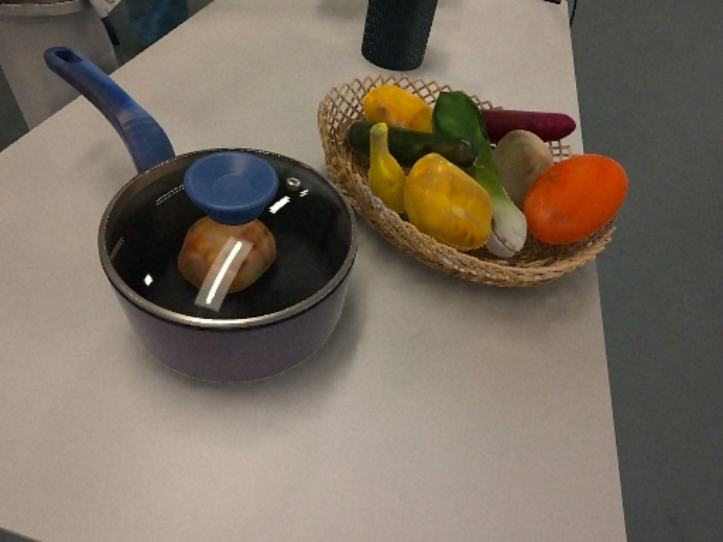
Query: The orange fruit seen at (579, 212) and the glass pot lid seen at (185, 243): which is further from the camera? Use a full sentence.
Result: Of the orange fruit seen at (579, 212) and the glass pot lid seen at (185, 243), the one sitting further away is the orange fruit.
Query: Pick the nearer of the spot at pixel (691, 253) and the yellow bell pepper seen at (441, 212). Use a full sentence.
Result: Of the yellow bell pepper seen at (441, 212) and the spot at pixel (691, 253), the one nearer the lens is the yellow bell pepper seen at (441, 212).
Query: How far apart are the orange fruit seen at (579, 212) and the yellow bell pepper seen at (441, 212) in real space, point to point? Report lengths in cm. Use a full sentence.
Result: From the orange fruit seen at (579, 212) to the yellow bell pepper seen at (441, 212) it is 12.7 centimetres.
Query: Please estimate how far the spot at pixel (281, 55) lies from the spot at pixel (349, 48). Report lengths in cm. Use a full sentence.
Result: The spot at pixel (349, 48) lies at a distance from the spot at pixel (281, 55) of about 11.2 centimetres.
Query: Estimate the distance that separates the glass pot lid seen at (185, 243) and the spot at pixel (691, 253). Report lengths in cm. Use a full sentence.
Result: The distance separating the glass pot lid seen at (185, 243) and the spot at pixel (691, 253) is roughly 195.5 centimetres.
